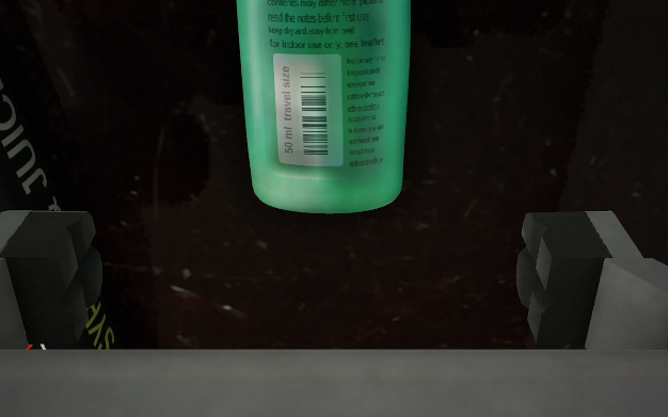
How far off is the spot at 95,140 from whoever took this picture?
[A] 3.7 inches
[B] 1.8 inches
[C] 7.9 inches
[C] 7.9 inches
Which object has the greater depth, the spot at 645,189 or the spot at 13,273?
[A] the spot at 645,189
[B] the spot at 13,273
[A] the spot at 645,189
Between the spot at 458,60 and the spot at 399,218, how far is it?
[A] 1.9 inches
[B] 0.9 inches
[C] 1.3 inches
[A] 1.9 inches
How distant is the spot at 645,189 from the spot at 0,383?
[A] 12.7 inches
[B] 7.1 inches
[B] 7.1 inches
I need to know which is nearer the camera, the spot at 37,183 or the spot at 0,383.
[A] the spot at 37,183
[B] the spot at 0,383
[B] the spot at 0,383
